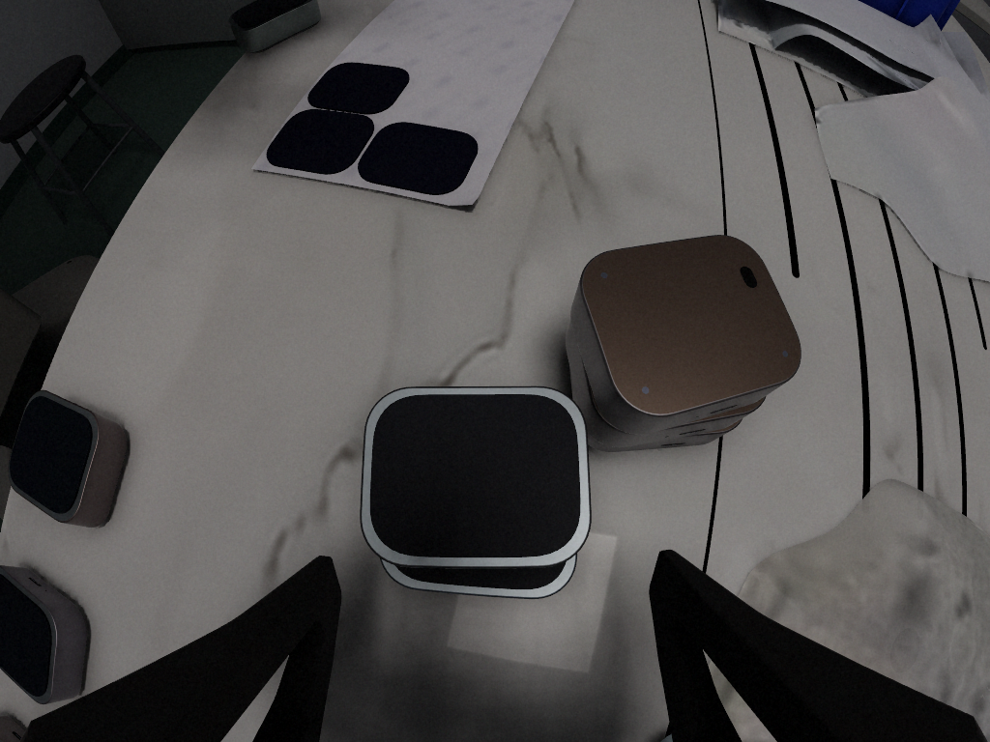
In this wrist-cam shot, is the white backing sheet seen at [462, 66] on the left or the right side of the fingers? Left, that's it.
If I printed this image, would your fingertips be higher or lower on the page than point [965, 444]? In the image, the fingertips appear lower than point [965, 444].
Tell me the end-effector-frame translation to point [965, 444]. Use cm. In the end effector's own frame, reaching point [965, 444] takes a move of 23.3 cm to the right, 1.5 cm down and 6.0 cm forward.
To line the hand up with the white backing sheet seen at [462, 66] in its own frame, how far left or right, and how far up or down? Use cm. Move 1.7 cm to the left and 14.3 cm up.
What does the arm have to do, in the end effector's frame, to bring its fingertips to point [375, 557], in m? Using the gripper's own axes, the move from the fingertips to point [375, 557] is 0.039 m to the left, 0.034 m down and 0.040 m forward.
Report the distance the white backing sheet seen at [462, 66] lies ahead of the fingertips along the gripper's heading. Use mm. Approximately 208 mm.
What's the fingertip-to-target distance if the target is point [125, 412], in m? 0.172 m.
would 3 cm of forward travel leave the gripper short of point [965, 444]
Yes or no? Yes
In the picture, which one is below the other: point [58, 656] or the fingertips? Point [58, 656] appears below the fingertips in the picture.
